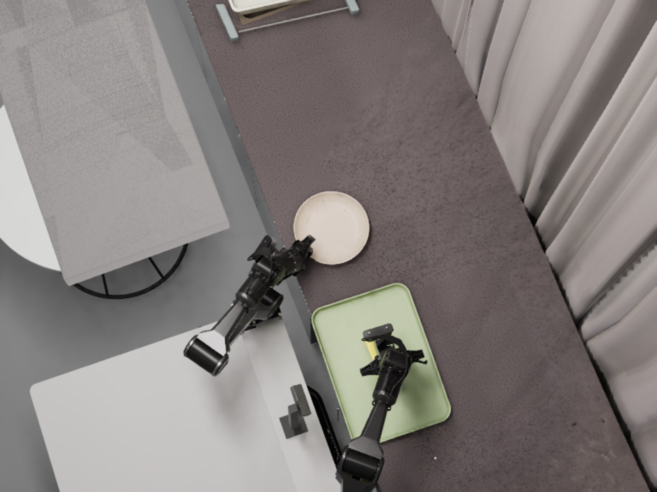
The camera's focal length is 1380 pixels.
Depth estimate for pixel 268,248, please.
3.33 m

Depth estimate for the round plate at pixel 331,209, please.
3.60 m

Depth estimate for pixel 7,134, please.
3.80 m

